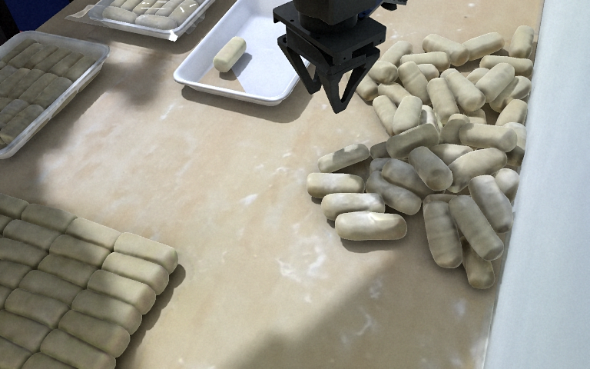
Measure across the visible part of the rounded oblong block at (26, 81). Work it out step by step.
True span ≈ 5.8 cm
Edge pixels: (9, 98), (40, 70)
Span in the image = sqrt((40 - 9)^2 + (98 - 70)^2) = 42 px
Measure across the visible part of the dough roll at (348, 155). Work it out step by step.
True span ≈ 6.2 cm
Edge pixels: (318, 167), (367, 148)
Span in the image = sqrt((367 - 318)^2 + (167 - 148)^2) = 53 px
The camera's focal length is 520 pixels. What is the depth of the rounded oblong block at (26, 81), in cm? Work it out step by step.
Distance from the camera = focal length * true span / span in the image = 520 * 5.8 / 42 = 71.8 cm
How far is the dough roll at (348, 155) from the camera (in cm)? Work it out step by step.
Distance from the camera = focal length * true span / span in the image = 520 * 6.2 / 53 = 60.8 cm
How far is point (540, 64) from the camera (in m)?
0.635
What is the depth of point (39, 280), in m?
0.500
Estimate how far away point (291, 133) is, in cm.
65.6
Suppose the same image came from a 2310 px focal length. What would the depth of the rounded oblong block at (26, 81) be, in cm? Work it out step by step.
Distance from the camera = focal length * true span / span in the image = 2310 * 5.8 / 42 = 319.0 cm
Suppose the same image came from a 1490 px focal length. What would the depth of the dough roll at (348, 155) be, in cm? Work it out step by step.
Distance from the camera = focal length * true span / span in the image = 1490 * 6.2 / 53 = 174.3 cm
